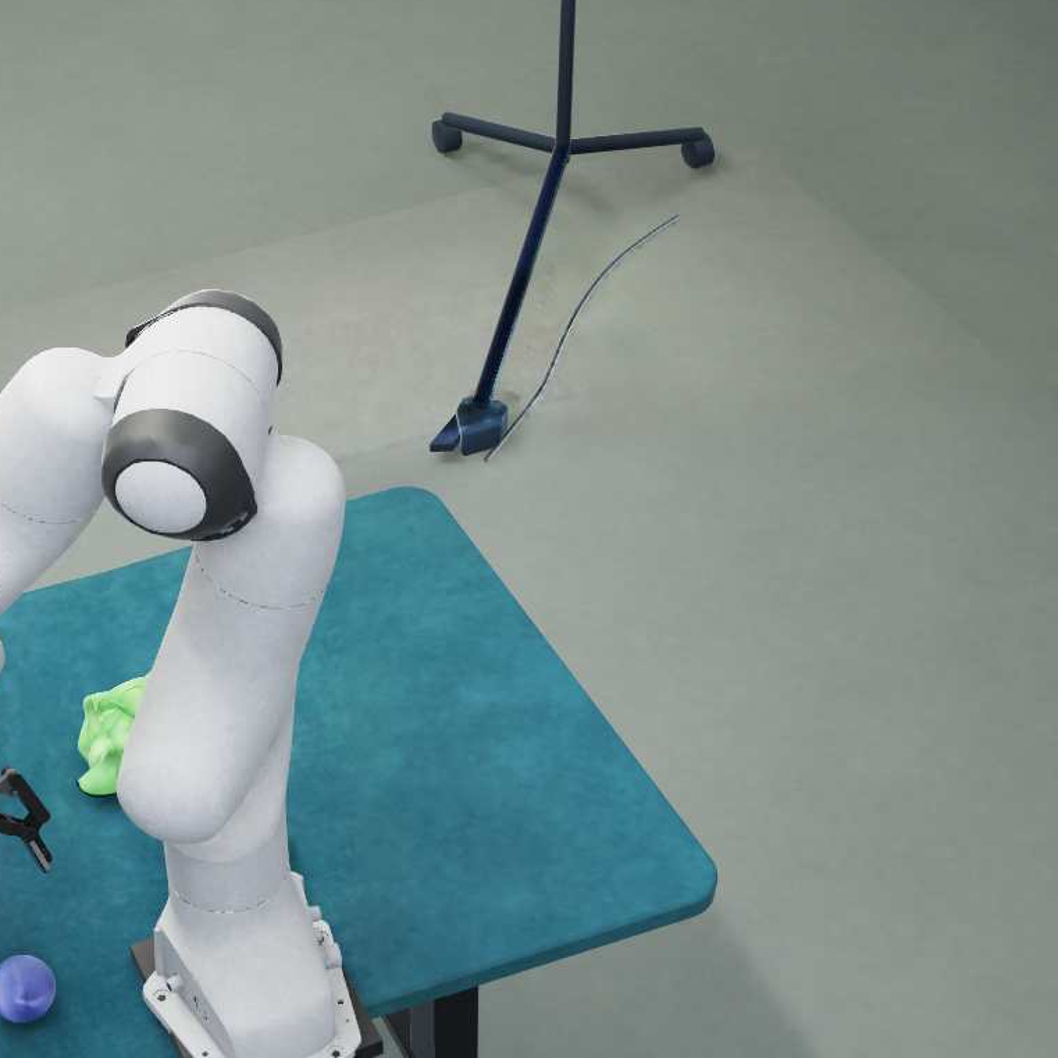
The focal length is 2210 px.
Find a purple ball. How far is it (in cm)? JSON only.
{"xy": [13, 983], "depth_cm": 201.9}
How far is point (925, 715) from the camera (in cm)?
333.4
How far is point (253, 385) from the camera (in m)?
1.622
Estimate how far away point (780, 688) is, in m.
3.387
